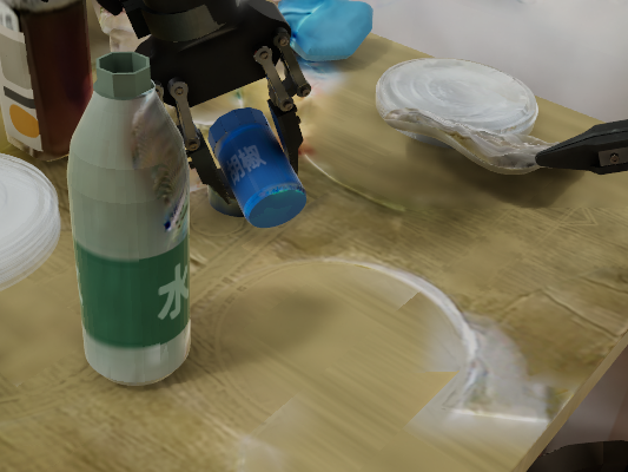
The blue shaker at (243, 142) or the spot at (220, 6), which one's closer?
The spot at (220, 6), it seems.
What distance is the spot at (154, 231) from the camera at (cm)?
41.7 centimeters, roughly.
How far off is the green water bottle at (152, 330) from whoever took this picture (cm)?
It's roughly 45.3 centimeters from the lens.
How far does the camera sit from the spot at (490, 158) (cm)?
That's 61.8 centimeters.
